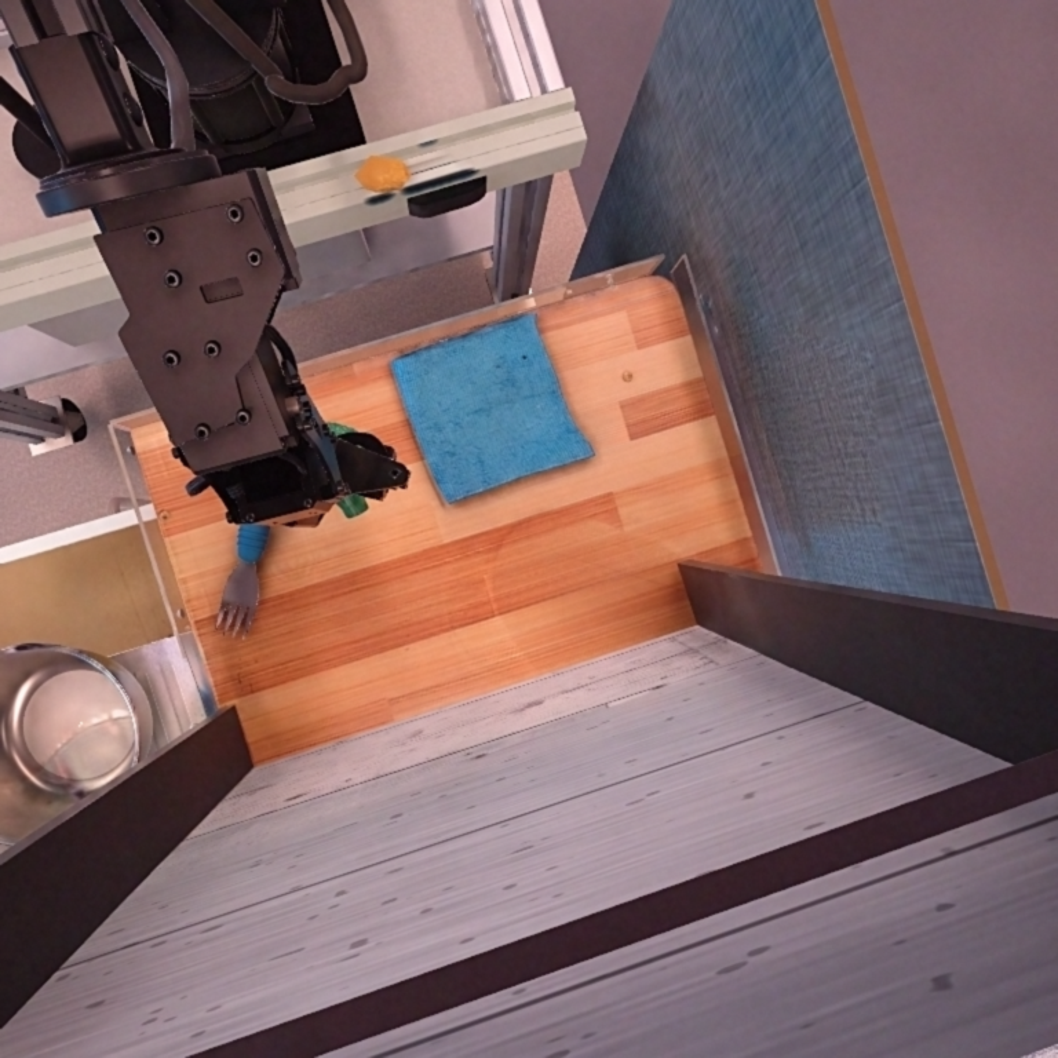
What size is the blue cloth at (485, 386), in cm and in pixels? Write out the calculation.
Physical size ≈ 10.7 cm
Endpoints: (467, 333), (516, 479)
Apparent size = √((516 − 467)² + (479 − 333)²) = 154 px
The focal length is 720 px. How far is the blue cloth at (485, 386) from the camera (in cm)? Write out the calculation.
Distance from the camera = focal length × physical size ÷ apparent size = 720 × 10.7 ÷ 154 = 50.0 cm
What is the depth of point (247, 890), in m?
0.28
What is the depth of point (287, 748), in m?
0.50
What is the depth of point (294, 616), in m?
0.50
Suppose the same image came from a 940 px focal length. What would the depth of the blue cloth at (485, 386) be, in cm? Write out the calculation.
Distance from the camera = focal length × physical size ÷ apparent size = 940 × 10.7 ÷ 154 = 65.3 cm
